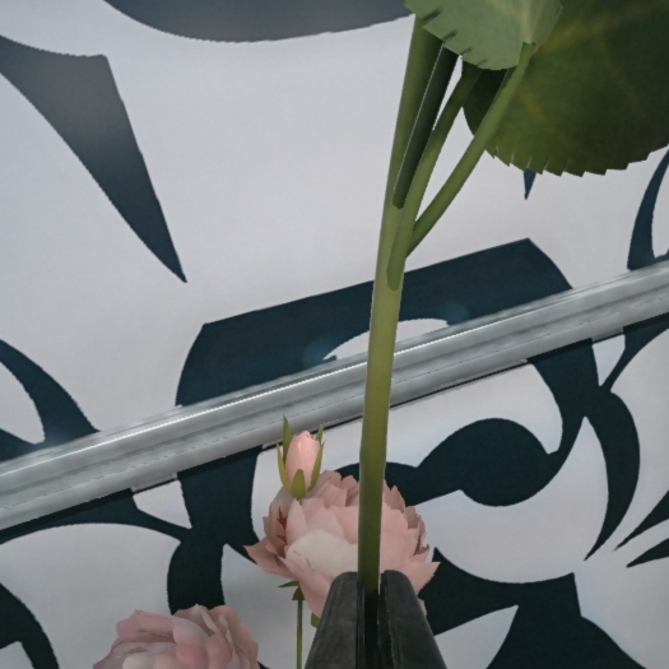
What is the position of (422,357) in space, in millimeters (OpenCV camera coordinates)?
(55, 16, 285)

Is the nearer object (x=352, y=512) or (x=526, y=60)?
(x=526, y=60)

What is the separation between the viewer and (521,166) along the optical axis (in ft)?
0.215

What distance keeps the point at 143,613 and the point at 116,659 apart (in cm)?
1.7

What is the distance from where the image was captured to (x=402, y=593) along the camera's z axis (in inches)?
3.19

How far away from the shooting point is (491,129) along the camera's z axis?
5.6 centimetres

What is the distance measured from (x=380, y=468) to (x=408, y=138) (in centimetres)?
5.0

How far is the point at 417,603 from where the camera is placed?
0.079 meters

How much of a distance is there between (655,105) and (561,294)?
283mm

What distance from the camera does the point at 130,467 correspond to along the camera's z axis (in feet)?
0.870

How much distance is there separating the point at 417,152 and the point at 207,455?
0.241m

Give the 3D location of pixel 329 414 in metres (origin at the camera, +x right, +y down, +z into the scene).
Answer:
(-0.002, 0.050, 0.277)

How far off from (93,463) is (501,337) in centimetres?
25.0

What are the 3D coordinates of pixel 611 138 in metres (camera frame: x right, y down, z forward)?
(0.038, -0.026, 0.065)

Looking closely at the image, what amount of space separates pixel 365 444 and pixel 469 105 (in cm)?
5.0

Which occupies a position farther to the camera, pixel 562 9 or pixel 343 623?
pixel 343 623

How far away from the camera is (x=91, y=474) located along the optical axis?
26.4 cm

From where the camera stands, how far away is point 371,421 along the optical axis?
7.5cm

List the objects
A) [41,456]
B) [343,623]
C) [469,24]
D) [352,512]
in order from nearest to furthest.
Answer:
1. [469,24]
2. [343,623]
3. [352,512]
4. [41,456]

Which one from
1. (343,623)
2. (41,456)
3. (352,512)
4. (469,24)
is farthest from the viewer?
(41,456)

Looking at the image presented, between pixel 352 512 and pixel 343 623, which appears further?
pixel 352 512

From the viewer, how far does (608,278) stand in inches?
13.20

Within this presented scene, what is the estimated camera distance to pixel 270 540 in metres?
0.177
